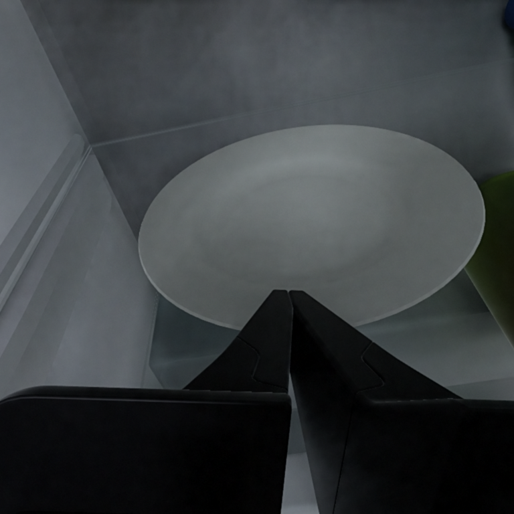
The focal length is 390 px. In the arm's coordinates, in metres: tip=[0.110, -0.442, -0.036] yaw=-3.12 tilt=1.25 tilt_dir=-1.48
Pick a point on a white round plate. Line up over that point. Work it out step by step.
White round plate: at (275, 221)
Going straight down, the gripper lands at: (297, 377)
Offset right in the picture ≈ -0.005 m
Offset up in the picture ≈ 0.083 m
Picture right, in the arm's axes = (cos(yaw), sin(yaw)) = (cos(-3.12), sin(-3.12)) = (-1.000, -0.022)
Picture up, in the arm's axes = (-sin(yaw), cos(yaw)) = (0.022, -1.000)
Move = offset right × picture right + offset up × picture up = -0.005 × (-1.000, -0.022) + 0.083 × (0.022, -1.000) = (0.007, -0.083) m
New position = tip + move = (0.110, -0.442) + (0.007, -0.083) = (0.117, -0.525) m
Length of the move = √(0.007² + (-0.083)²) = 0.083 m
Lined up before moving (within 0.02 m)? 0.083 ≥ 0.02, so no
